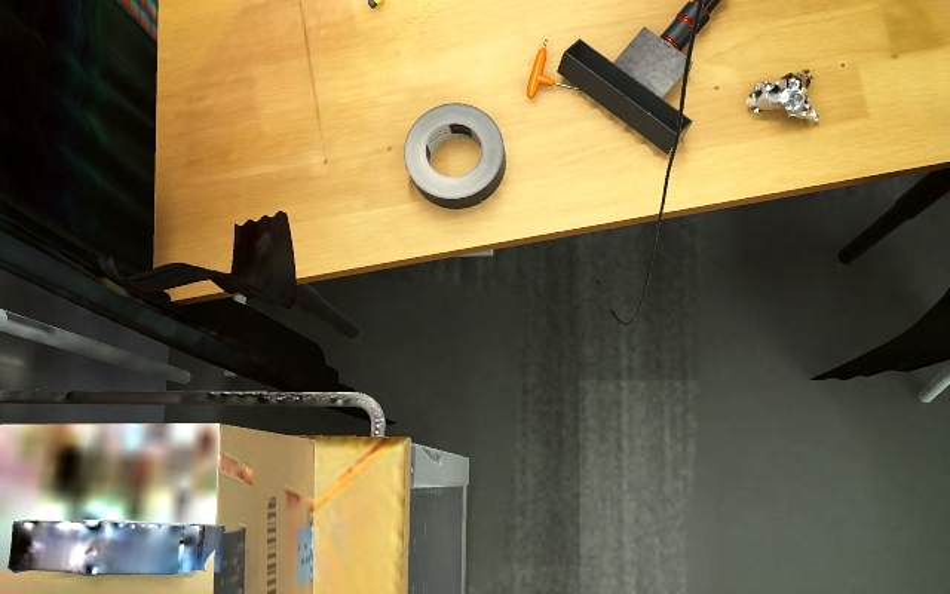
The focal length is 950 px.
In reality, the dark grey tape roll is 12.5 centimetres wide.
